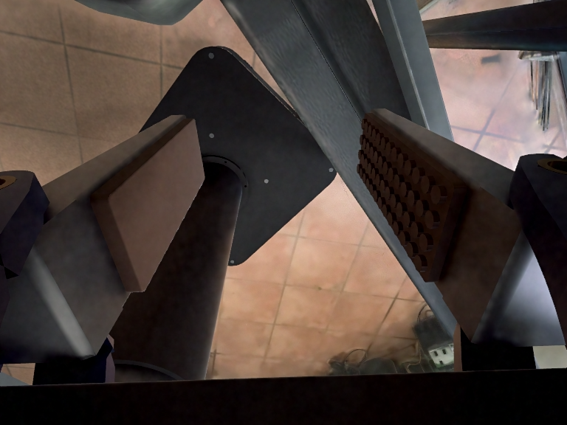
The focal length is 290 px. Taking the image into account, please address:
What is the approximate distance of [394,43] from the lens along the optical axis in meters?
0.163

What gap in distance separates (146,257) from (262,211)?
85.2cm

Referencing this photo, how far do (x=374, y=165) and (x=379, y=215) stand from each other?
16.1 cm

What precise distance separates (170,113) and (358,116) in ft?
2.225

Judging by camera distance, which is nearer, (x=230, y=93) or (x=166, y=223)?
(x=166, y=223)

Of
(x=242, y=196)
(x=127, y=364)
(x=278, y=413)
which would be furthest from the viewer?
(x=242, y=196)

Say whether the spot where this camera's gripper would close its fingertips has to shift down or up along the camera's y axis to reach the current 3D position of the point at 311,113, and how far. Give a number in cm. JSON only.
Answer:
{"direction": "up", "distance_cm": 4.3}

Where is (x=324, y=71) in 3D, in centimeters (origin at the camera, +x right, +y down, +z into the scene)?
(2.5, -8.7, 18.2)

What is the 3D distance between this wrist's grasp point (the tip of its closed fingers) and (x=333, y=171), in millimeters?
771

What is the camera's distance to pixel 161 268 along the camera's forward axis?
429mm

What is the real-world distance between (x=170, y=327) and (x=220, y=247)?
0.669ft

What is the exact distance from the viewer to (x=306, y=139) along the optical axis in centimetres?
79.9

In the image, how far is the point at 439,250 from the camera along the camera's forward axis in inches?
1.98

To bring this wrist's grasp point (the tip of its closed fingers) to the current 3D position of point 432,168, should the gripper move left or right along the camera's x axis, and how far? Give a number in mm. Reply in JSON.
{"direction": "right", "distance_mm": 27}

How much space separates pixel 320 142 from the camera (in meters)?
0.203

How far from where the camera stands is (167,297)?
387mm

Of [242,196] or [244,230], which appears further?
[244,230]

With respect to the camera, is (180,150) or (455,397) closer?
(455,397)

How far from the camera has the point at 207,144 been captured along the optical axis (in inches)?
31.41

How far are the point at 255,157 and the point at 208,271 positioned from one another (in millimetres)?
429

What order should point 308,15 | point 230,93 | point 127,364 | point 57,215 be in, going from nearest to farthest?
1. point 57,215
2. point 308,15
3. point 127,364
4. point 230,93

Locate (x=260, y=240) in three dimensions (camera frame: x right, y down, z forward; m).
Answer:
(-0.076, 0.093, 0.962)

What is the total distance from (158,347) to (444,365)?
1.629m

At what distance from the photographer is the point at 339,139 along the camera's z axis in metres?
0.203

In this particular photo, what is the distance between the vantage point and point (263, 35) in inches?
6.74

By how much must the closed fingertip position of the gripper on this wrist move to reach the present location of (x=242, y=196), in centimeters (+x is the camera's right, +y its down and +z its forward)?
(-11.9, -2.4, 76.8)

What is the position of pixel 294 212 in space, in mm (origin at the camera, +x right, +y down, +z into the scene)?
(33, 1, 913)
